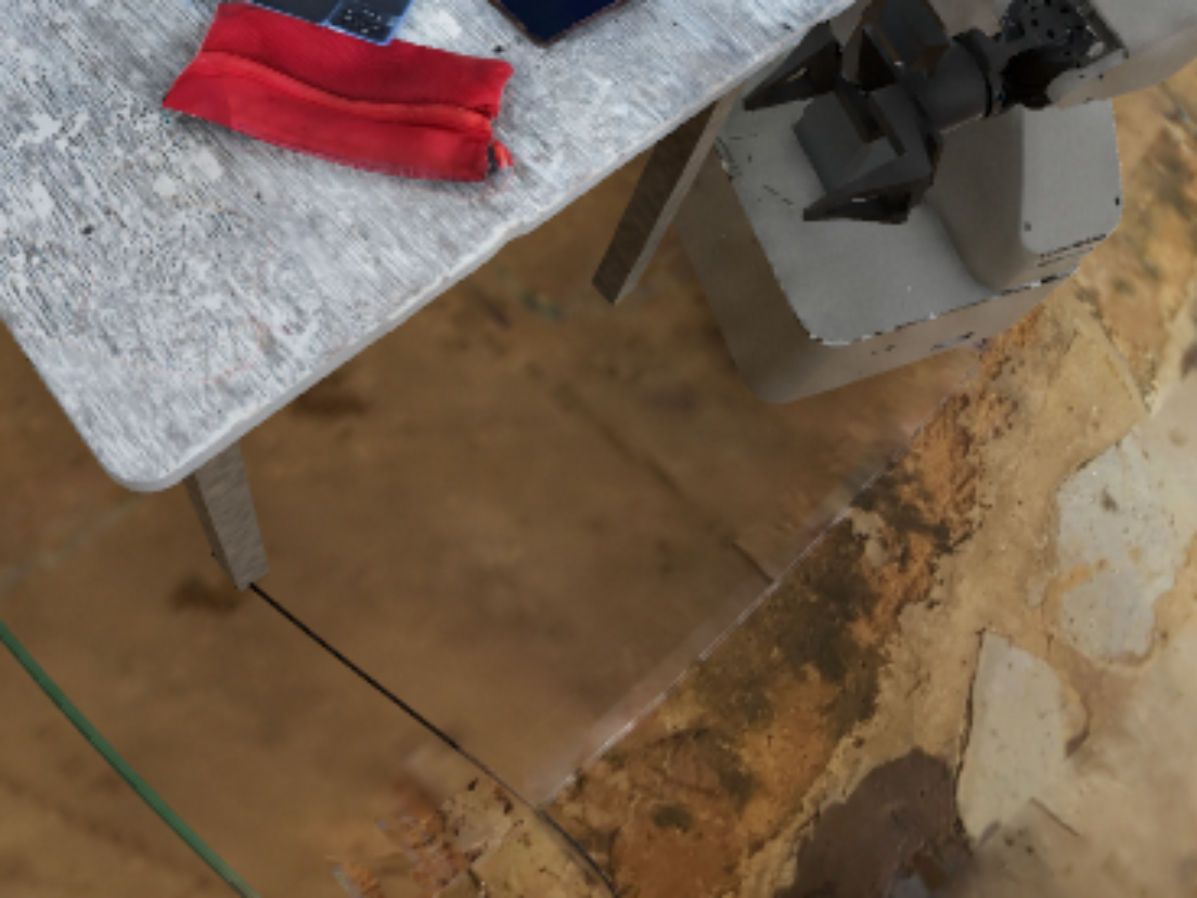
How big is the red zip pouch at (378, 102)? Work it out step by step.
Actual size ≈ 21.9 cm
Edges: (191, 61), (491, 128)
Apparent size = √((491 − 191)² + (128 − 61)²) = 307 px
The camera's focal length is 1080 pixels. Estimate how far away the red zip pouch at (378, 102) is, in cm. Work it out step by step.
Distance = focal length × actual size ÷ apparent size = 1080 × 21.9 ÷ 307 = 77.0 cm
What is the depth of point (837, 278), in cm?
126.0
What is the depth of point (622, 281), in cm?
143.8
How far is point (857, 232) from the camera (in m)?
1.296
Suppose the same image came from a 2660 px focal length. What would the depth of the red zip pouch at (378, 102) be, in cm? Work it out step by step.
Distance = focal length × actual size ÷ apparent size = 2660 × 21.9 ÷ 307 = 189.8 cm
